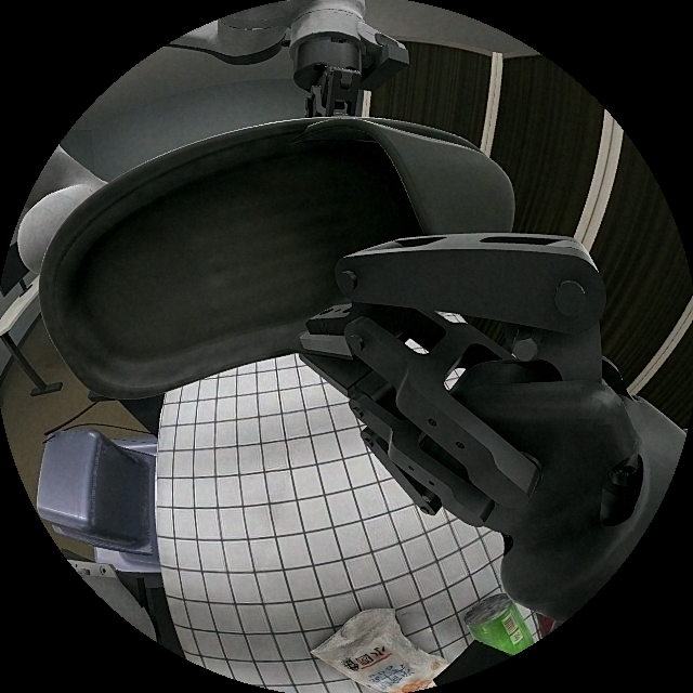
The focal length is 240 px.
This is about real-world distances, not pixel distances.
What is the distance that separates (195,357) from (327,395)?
321 mm

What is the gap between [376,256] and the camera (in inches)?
1.91

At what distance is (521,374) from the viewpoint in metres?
0.05

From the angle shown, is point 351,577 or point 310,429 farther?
point 310,429

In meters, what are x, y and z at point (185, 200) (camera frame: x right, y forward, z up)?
(-0.059, 0.064, 0.053)

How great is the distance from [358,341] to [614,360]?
100.0 centimetres

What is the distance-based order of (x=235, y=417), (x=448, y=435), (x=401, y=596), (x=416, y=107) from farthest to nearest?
1. (x=416, y=107)
2. (x=235, y=417)
3. (x=401, y=596)
4. (x=448, y=435)

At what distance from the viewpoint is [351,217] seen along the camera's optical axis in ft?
0.34

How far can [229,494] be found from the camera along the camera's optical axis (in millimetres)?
266

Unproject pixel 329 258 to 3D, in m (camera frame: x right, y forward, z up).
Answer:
(-0.008, 0.110, 0.042)

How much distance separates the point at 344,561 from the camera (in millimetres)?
219

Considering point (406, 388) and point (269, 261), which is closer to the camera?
point (406, 388)

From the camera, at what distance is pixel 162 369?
0.282 feet

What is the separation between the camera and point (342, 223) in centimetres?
10.3

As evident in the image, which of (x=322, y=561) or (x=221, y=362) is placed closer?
(x=221, y=362)

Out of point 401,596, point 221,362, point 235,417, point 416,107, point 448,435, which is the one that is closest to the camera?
point 448,435

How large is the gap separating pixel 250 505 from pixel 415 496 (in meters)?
0.27

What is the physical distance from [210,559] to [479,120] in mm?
1436

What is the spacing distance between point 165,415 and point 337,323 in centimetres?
42.7

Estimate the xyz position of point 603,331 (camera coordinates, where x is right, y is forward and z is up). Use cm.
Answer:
(83.8, 46.8, 4.8)

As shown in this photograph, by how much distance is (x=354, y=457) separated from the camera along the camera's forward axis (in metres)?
0.33

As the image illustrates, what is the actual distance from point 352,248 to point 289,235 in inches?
1.30

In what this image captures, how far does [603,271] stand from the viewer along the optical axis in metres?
0.40
